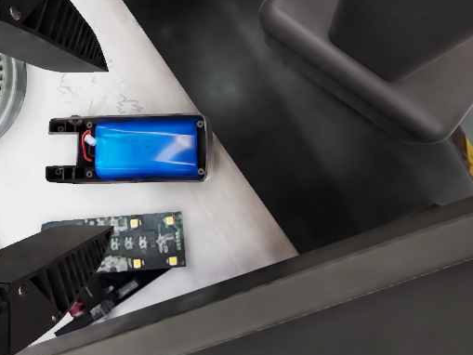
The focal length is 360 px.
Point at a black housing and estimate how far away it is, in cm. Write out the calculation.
Pixel: (189, 134)
Opposite edges: (77, 149), (213, 147)
Apparent span = sqrt((213 - 77)^2 + (149 - 147)^2) = 136 px
Real span: about 9.0 cm
Distance = focal length * real span / apparent span = 360 * 9.0 / 136 = 23.8 cm
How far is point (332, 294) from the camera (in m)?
0.158
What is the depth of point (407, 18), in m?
0.440
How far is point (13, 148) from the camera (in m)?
0.265
